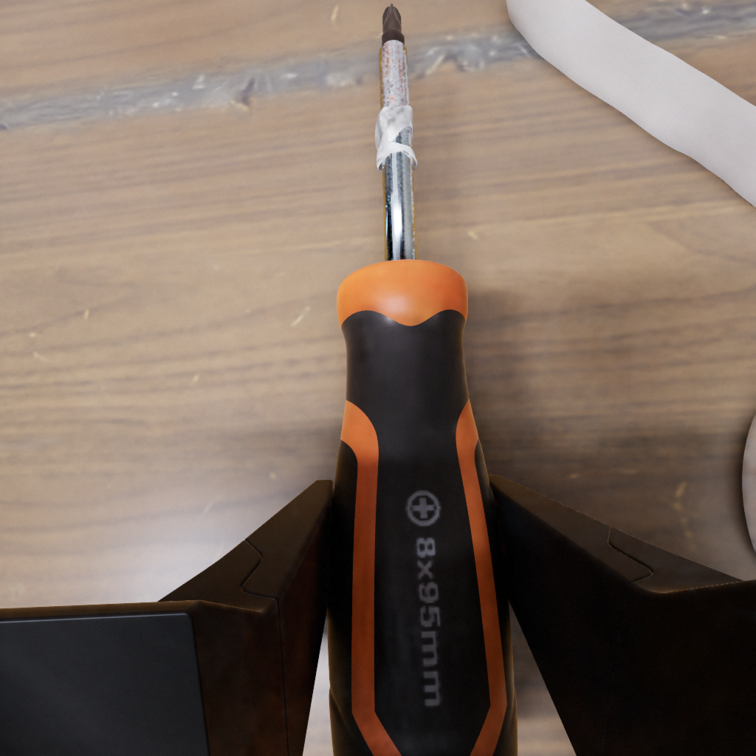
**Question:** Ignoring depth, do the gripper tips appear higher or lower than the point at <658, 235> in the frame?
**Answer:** In the frame, the gripper tips appear lower than the point at <658, 235>.

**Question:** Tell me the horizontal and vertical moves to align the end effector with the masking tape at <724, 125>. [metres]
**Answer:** 0.105 m right and 0.096 m up, then it's aligned.

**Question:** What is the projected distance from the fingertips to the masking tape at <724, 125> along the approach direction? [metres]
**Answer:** 0.051 m forward.

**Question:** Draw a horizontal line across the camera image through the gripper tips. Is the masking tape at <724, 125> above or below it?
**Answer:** The masking tape at <724, 125> appears above the gripper tips in the camera image.

